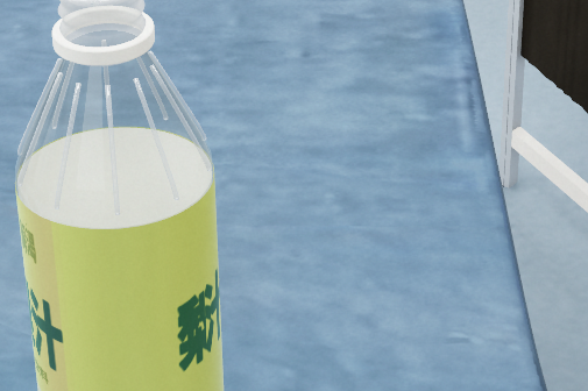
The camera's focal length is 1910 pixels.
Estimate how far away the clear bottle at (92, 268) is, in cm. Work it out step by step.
Physical span ≈ 6.2 cm
Opposite edges: (24, 271), (218, 263)
Apparent span = sqrt((218 - 24)^2 + (271 - 263)^2) = 194 px
Depth = focal length * physical span / apparent span = 1910 * 6.2 / 194 = 61.0 cm
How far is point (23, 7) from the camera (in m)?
1.051
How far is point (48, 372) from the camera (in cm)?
63.0
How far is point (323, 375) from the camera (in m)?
0.754
